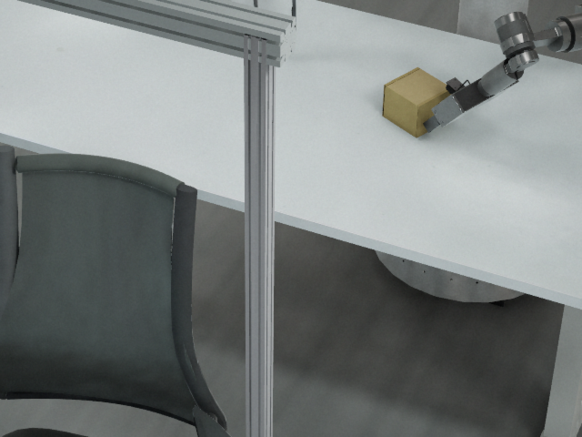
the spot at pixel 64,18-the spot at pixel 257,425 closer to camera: the spot at pixel 257,425
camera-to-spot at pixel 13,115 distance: 11.3 ft
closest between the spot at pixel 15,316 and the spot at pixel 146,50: the spot at pixel 15,316
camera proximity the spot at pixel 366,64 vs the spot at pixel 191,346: the spot at pixel 191,346
